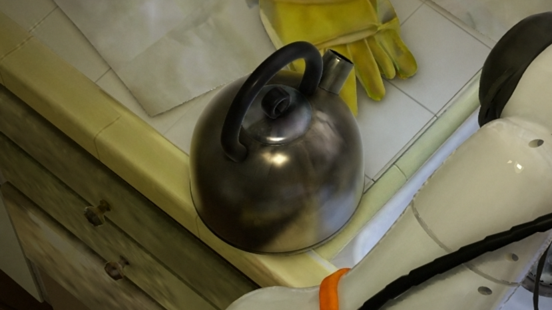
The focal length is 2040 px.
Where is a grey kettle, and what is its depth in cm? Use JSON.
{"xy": [236, 170], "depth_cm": 213.6}
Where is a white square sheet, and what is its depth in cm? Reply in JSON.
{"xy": [145, 22], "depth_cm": 238.0}
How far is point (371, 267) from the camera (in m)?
1.628
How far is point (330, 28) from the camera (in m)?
2.312
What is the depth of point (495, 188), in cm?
157.2
